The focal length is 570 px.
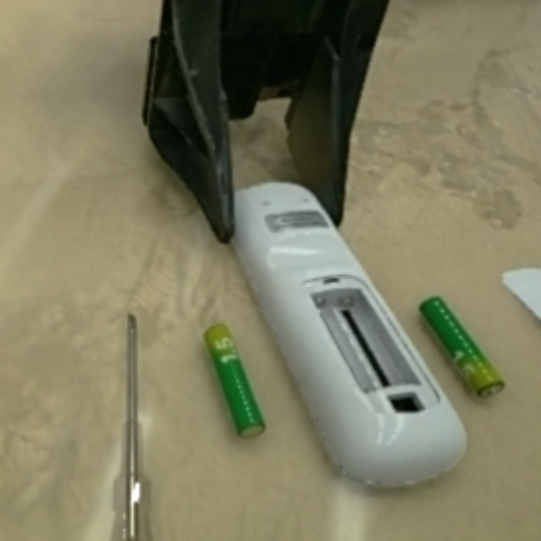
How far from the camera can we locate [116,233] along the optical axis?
0.253 meters

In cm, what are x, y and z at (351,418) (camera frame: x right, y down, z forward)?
(2.3, 4.8, 19.3)

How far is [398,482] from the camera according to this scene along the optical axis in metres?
0.195

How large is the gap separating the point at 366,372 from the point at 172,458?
77mm

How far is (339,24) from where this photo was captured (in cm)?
25.8

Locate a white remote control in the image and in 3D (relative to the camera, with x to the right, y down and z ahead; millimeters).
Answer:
(366, 412), at (28, 46, 193)

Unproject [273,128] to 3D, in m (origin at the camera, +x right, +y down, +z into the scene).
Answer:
(-0.003, -0.082, 0.346)

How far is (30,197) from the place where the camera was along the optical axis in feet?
0.842

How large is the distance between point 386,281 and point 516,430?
7.6cm

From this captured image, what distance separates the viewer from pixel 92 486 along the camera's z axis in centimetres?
17.0

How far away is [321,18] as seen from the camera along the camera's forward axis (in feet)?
0.899

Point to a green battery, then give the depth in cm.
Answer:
(474, 364), 23.4 cm

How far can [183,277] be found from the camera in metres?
0.244

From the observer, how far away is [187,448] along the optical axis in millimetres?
188
